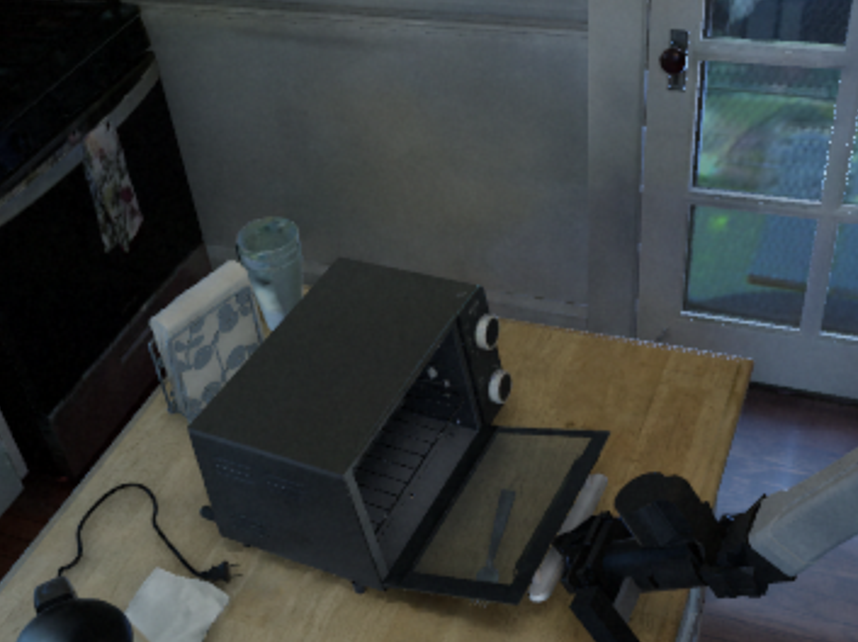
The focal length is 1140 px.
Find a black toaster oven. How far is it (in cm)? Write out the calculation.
Position in the image: (360, 368)
Opposite edges: (346, 578), (469, 282)
Span in pixels = sqrt((469 - 346)^2 + (578 - 282)^2) = 321 px
True span ≈ 39.3 cm
Distance from the camera = focal length * true span / span in pixels = 1140 * 39.3 / 321 = 139.6 cm
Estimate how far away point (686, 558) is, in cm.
110.2
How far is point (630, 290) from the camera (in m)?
2.764
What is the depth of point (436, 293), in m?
1.414
